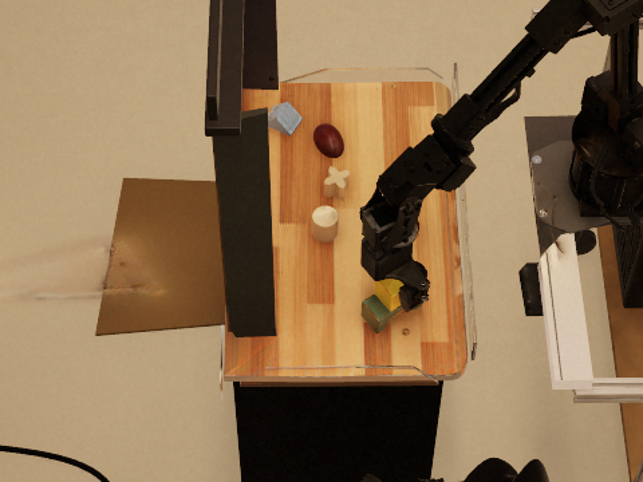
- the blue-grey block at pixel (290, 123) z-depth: 179 centimetres
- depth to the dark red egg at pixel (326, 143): 177 centimetres
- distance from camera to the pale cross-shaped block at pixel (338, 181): 172 centimetres
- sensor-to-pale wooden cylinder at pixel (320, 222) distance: 168 centimetres
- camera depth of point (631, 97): 156 centimetres
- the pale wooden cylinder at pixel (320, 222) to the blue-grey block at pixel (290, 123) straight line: 16 centimetres
